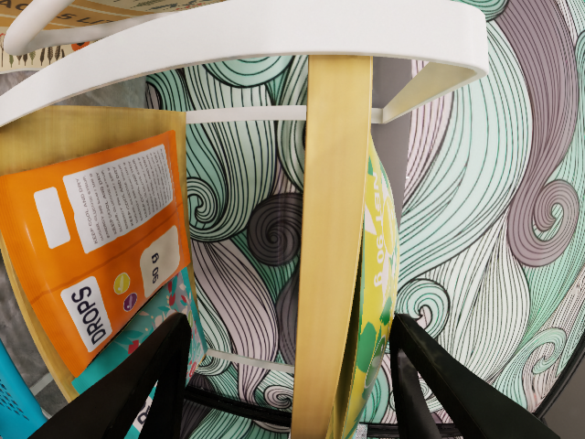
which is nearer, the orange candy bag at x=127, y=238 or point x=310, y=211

Point x=310, y=211, by the look of it.

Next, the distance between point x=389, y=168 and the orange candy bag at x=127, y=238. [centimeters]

Just about 22.0 cm.

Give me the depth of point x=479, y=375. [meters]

0.441 m or so.

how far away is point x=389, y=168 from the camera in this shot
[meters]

That's 0.246 m.

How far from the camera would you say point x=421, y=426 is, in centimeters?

Maybe 7.6 cm.

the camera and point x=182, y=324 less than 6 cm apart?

no

